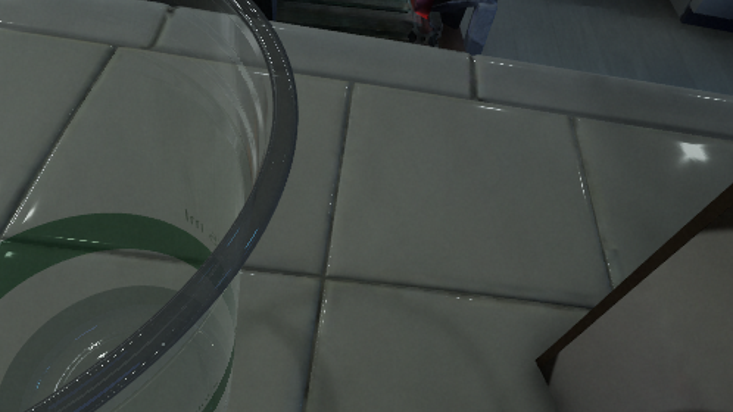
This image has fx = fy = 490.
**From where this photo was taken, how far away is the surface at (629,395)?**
Depth: 121 mm.

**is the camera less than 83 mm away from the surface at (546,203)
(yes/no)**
no

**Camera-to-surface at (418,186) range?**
It's 206 mm away.

